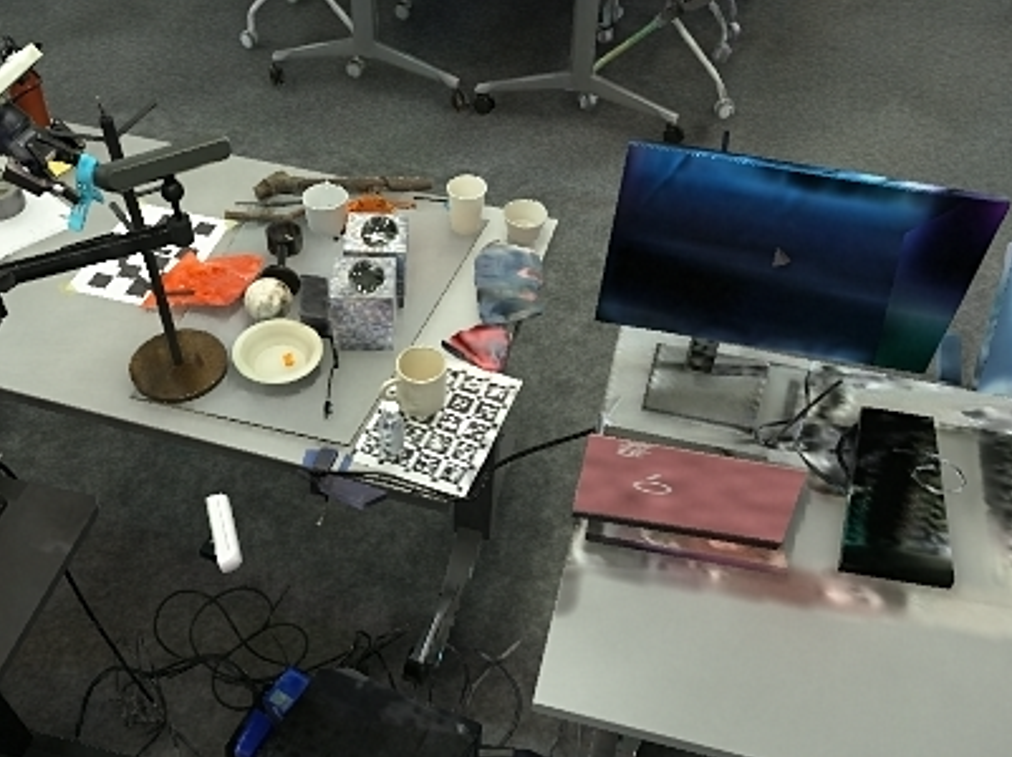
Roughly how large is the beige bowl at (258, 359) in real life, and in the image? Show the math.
Actual size ≈ 15.7 cm
Opposite edges: (232, 350), (322, 350)
Size in the image = 322 - 232 = 90 px
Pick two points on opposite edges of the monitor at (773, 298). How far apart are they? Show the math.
Actual size ≈ 52.2 cm
Opposite edges: (603, 271), (948, 327)
Size in the image = sqrt((948 - 603)^2 + (327 - 271)^2) = 350 px
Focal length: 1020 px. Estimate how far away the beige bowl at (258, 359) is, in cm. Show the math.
Depth = focal length * actual size / size in the image = 1020 * 15.7 / 90 = 177.9 cm
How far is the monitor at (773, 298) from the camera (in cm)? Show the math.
Depth = focal length * actual size / size in the image = 1020 * 52.2 / 350 = 152.1 cm
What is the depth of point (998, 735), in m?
1.384
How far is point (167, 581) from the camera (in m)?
2.378
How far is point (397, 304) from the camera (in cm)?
190.8
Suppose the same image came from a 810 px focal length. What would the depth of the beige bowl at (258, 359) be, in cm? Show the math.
Depth = focal length * actual size / size in the image = 810 * 15.7 / 90 = 141.3 cm
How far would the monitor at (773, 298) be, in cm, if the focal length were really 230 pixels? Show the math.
Depth = focal length * actual size / size in the image = 230 * 52.2 / 350 = 34.3 cm
